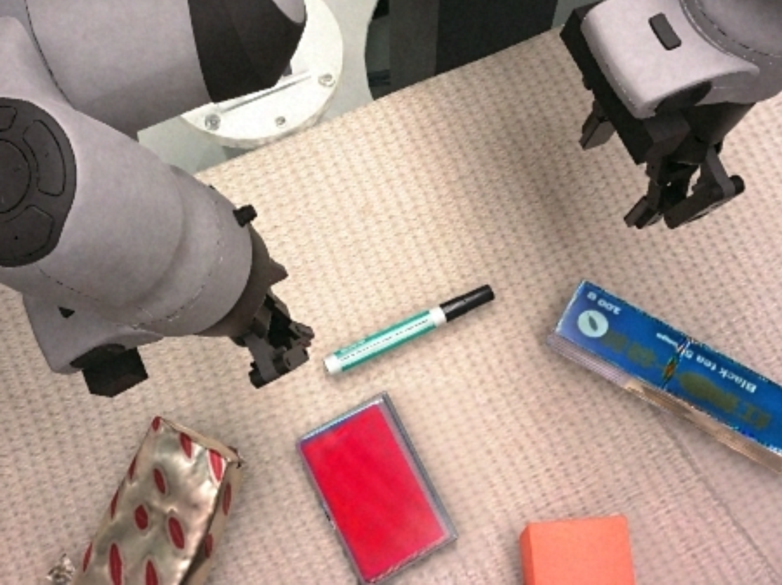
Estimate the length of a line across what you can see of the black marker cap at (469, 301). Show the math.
Real span: about 4.4 cm
Edge pixels: (443, 313), (492, 291)
Span in pixels = sqrt((492 - 443)^2 + (313 - 291)^2) = 54 px
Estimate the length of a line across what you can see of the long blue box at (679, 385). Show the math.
Real span: about 6.3 cm
Edge pixels: (665, 411), (702, 344)
Span in pixels = sqrt((702 - 665)^2 + (411 - 344)^2) = 77 px
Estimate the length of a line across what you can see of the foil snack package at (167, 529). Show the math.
Real span: about 8.8 cm
Edge pixels: (114, 494), (213, 561)
Span in pixels = sqrt((213 - 114)^2 + (561 - 494)^2) = 120 px
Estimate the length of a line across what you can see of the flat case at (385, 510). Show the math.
Real span: about 12.5 cm
Edge pixels: (338, 416), (412, 565)
Span in pixels = sqrt((412 - 338)^2 + (565 - 416)^2) = 166 px
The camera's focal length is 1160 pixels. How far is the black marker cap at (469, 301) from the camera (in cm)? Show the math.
Depth = focal length * real span / span in pixels = 1160 * 4.4 / 54 = 94.5 cm
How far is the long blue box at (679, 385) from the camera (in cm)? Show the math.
Depth = focal length * real span / span in pixels = 1160 * 6.3 / 77 = 94.9 cm
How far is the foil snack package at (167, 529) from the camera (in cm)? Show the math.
Depth = focal length * real span / span in pixels = 1160 * 8.8 / 120 = 85.1 cm
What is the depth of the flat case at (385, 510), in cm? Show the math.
Depth = focal length * real span / span in pixels = 1160 * 12.5 / 166 = 87.3 cm
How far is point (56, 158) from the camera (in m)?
0.484
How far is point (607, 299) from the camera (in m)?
0.902
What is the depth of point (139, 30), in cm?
53.0
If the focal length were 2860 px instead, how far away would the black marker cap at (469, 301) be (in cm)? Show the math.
Depth = focal length * real span / span in pixels = 2860 * 4.4 / 54 = 233.0 cm
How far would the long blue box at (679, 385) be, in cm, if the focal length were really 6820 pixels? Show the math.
Depth = focal length * real span / span in pixels = 6820 * 6.3 / 77 = 558.0 cm
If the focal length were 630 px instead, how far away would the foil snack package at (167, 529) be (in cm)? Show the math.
Depth = focal length * real span / span in pixels = 630 * 8.8 / 120 = 46.2 cm
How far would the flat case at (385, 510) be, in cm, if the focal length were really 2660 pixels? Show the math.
Depth = focal length * real span / span in pixels = 2660 * 12.5 / 166 = 200.3 cm
